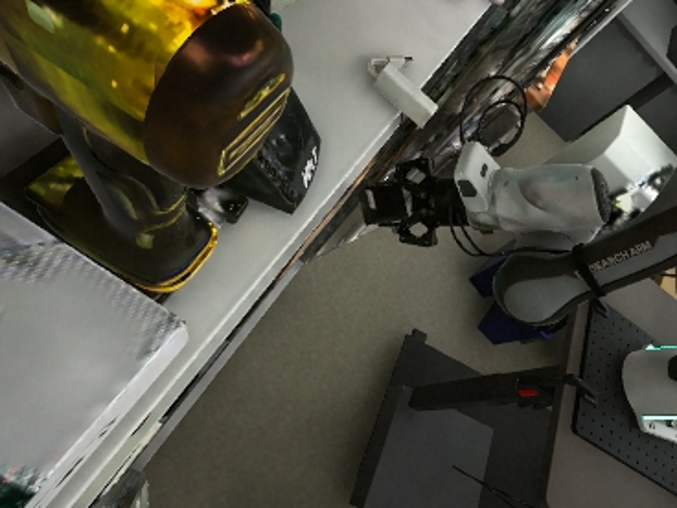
<question>how far between the surface at column 48, row 404 and the surface at column 26, row 26</question>
<answer>15.0 cm</answer>
<question>Distance from camera: which is greater, the surface at column 521, row 427 or the surface at column 48, row 404?</question>
<answer>the surface at column 521, row 427</answer>
<question>What is the depth value of the surface at column 120, row 170?</question>
<answer>19.2 cm</answer>
